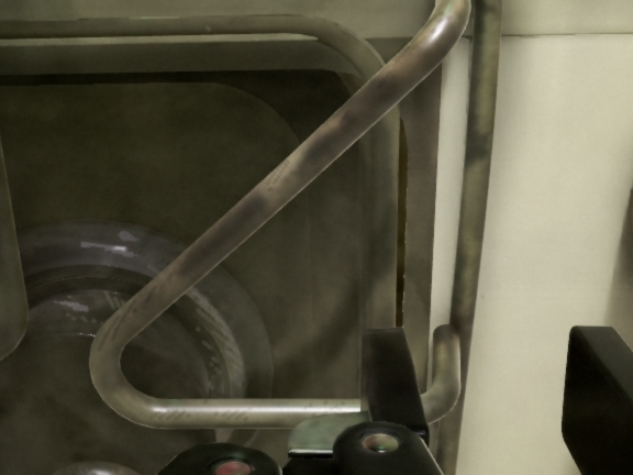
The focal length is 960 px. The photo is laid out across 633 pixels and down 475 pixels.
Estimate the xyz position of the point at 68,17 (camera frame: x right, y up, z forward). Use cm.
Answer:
(-5.8, 5.1, 22.3)

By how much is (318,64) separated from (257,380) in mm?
109

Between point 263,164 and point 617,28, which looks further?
point 263,164

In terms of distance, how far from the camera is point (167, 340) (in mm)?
271

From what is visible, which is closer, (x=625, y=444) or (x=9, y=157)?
(x=625, y=444)

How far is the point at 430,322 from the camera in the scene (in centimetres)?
26.7

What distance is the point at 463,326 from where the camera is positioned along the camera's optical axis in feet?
0.85

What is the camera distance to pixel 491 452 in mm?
290

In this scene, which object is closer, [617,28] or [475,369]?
[617,28]

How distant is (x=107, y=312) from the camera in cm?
26.7

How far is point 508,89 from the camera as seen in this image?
0.769ft

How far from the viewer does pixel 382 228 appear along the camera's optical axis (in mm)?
251

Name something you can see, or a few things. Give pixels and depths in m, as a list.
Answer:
- grate (395, 85): 0.190 m

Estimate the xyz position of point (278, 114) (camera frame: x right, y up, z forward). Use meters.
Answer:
(-0.010, 0.033, 0.257)

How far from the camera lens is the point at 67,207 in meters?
0.27

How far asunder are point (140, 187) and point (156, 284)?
59 millimetres

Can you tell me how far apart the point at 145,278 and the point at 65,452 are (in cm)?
5.3

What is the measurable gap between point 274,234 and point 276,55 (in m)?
0.06
